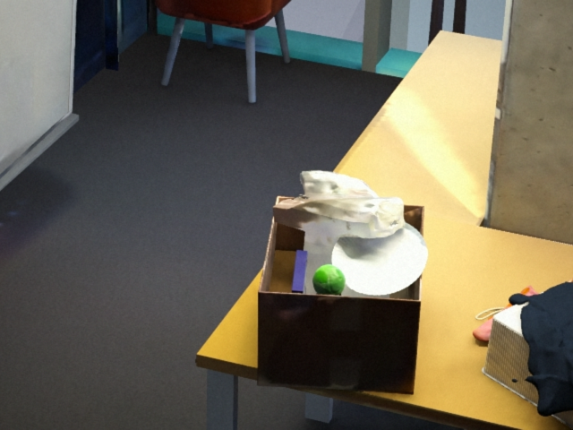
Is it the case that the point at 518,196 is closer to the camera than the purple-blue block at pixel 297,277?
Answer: no
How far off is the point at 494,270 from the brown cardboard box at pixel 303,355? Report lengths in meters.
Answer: 0.79
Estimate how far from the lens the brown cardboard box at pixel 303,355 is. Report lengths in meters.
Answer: 4.35
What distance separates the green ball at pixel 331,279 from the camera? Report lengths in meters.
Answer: 4.29
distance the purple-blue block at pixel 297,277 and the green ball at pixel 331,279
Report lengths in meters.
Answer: 0.09
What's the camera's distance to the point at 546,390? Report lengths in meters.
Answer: 4.23
